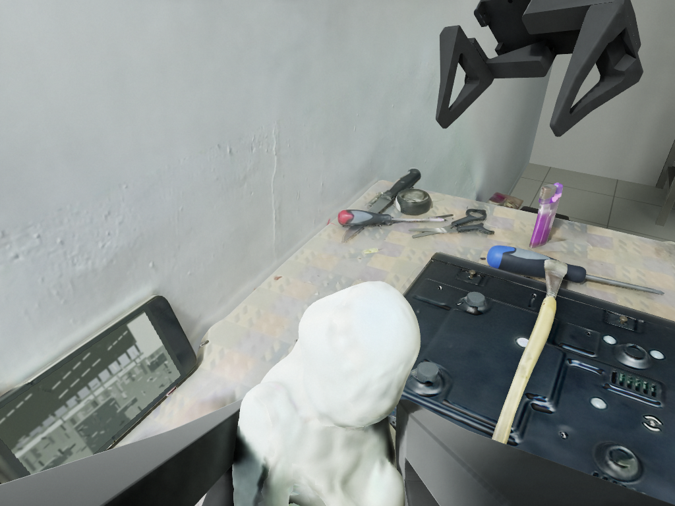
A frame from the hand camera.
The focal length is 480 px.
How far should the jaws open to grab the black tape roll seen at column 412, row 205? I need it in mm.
46 mm.
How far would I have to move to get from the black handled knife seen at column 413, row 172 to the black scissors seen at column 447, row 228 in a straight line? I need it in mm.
144 mm.
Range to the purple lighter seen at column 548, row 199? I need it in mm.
503 mm.
